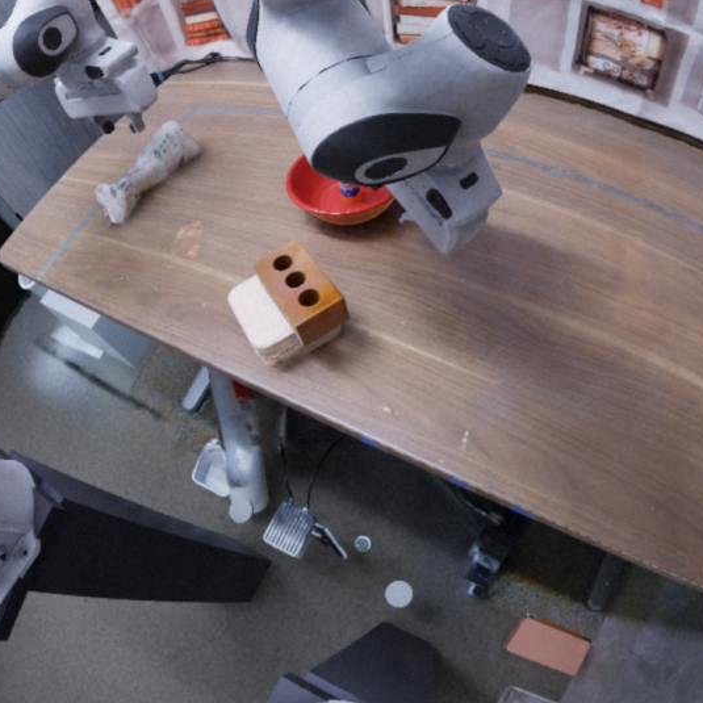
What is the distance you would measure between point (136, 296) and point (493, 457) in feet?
1.675

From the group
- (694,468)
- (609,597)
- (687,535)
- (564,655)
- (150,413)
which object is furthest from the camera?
(150,413)

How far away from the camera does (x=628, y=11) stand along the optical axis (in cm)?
51.3

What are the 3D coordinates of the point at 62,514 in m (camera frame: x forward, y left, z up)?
(0.474, 0.352, -0.186)

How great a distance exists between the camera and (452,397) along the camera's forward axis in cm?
47.7

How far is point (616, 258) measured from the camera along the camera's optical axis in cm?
53.4

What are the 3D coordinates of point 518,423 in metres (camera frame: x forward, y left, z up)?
(0.452, -0.168, -0.070)

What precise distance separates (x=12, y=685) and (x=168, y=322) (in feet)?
5.437

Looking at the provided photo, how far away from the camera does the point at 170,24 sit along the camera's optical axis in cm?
91.9

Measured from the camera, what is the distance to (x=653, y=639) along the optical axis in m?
0.693

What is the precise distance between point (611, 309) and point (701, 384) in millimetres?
139

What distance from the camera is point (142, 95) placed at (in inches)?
21.73

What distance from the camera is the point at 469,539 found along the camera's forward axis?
3.896ft

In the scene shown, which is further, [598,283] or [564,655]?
[564,655]

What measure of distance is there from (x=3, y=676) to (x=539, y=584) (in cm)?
189.9

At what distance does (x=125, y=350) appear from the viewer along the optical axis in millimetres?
1556

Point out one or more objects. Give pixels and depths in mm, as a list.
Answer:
- salmon-pink case [553,643]: 961 mm
- brown toy brick [314,291]: 459 mm

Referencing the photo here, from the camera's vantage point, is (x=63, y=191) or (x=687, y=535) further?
(x=63, y=191)
